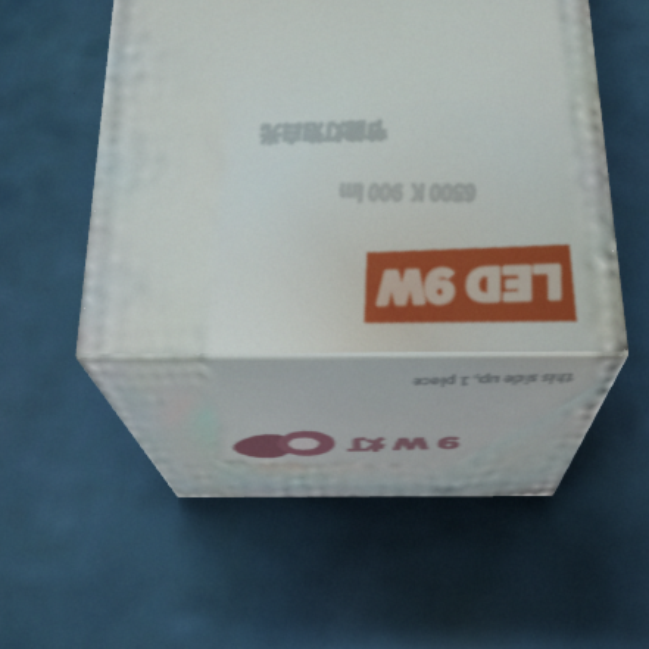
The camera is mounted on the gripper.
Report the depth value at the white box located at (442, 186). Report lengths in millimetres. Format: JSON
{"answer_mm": 207}
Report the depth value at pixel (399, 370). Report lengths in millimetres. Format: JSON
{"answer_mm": 197}
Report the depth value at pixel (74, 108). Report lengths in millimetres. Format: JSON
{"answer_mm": 332}
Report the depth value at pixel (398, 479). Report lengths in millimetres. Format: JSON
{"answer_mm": 260}
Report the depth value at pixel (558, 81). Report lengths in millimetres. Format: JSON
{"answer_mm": 216}
